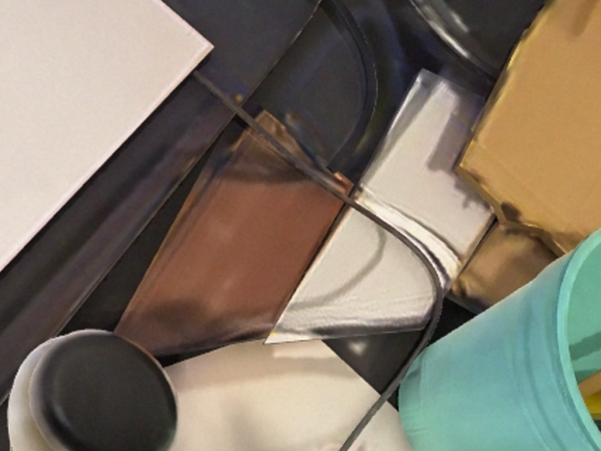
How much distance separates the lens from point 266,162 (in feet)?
1.025

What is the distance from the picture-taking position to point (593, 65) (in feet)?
1.237

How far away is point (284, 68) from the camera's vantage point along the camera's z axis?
0.335 metres

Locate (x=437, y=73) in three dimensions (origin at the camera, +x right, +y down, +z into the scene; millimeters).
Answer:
(58, -64, 361)

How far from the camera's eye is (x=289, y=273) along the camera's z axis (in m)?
0.300

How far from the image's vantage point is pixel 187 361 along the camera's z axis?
0.281 m

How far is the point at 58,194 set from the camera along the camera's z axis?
0.825ft

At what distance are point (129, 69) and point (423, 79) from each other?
12.9 centimetres

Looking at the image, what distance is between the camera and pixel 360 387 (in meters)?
0.301

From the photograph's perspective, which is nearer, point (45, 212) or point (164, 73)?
point (45, 212)

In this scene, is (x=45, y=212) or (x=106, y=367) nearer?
(x=106, y=367)

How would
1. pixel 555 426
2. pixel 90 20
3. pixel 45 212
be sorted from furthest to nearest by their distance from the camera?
pixel 90 20
pixel 45 212
pixel 555 426

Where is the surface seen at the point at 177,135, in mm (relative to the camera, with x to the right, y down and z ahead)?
(-43, -31, 288)

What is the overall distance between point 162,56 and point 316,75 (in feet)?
0.265

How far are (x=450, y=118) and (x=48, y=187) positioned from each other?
171mm

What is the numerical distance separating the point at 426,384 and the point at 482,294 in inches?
2.32

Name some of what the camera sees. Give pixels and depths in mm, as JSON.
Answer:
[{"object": "flat tan board", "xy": [572, 104], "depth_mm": 366}]

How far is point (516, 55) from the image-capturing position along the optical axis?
1.192 feet
